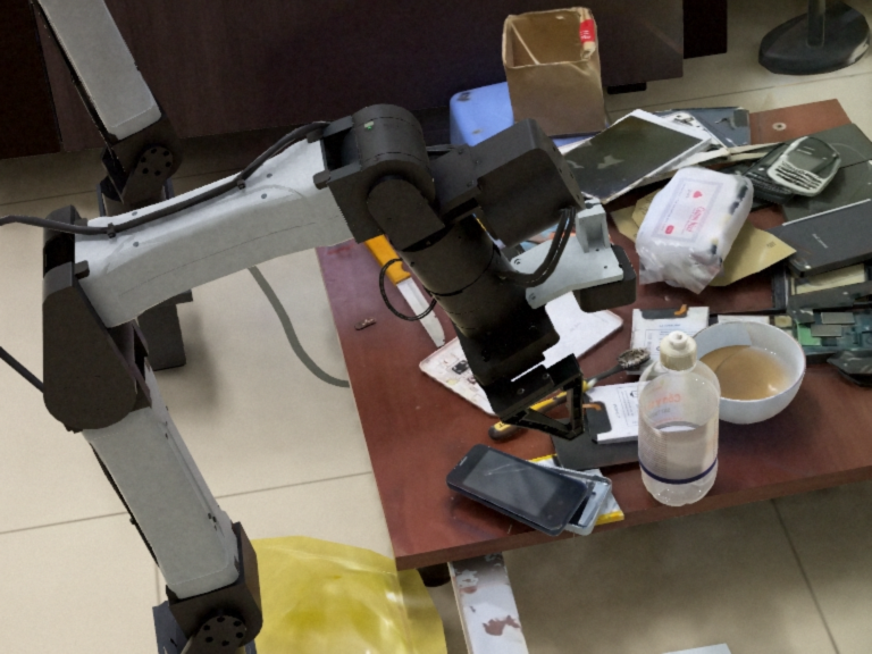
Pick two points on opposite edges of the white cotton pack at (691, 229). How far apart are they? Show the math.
Physical size ≈ 8.8 cm
Edges: (647, 213), (731, 245)
Apparent size = √((731 − 647)² + (245 − 213)²) = 90 px
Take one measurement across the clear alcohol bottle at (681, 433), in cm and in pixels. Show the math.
Physical size ≈ 6.8 cm
Edges: (638, 433), (718, 433)
Apparent size = 718 − 638 = 80 px
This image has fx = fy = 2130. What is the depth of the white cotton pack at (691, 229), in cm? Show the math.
Depth = focal length × physical size / apparent size = 2130 × 8.8 / 90 = 208.3 cm
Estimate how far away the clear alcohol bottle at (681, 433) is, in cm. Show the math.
Depth = focal length × physical size / apparent size = 2130 × 6.8 / 80 = 181.1 cm
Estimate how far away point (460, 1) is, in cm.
239.6
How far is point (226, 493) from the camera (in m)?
2.12
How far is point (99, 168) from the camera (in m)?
2.62
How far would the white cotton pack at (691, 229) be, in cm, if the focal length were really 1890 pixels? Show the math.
Depth = focal length × physical size / apparent size = 1890 × 8.8 / 90 = 184.8 cm
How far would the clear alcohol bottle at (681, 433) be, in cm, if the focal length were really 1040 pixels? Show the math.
Depth = focal length × physical size / apparent size = 1040 × 6.8 / 80 = 88.4 cm
